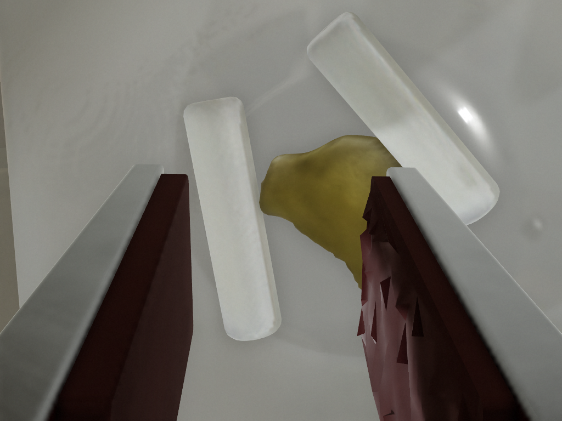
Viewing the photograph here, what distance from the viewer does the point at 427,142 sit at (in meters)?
0.102

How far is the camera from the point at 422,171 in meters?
0.104

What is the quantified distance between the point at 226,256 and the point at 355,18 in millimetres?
42

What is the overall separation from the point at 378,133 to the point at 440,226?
1.80 inches

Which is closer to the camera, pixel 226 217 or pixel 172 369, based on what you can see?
pixel 172 369

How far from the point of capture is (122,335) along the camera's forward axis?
0.044 m

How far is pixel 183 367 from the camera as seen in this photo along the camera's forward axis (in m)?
0.073

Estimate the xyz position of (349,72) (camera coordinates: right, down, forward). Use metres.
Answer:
(0.010, -0.021, 0.100)

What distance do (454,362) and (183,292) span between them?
0.121 ft

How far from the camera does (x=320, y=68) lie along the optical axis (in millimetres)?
102

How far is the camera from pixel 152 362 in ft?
0.171

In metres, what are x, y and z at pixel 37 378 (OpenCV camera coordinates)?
(-0.014, 0.010, 0.038)

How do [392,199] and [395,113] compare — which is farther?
[395,113]

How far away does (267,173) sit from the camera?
0.350 feet

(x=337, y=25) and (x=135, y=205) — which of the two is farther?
(x=337, y=25)

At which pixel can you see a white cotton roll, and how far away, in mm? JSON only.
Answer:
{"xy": [239, 197], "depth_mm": 104}

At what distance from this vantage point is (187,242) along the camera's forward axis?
0.250 feet
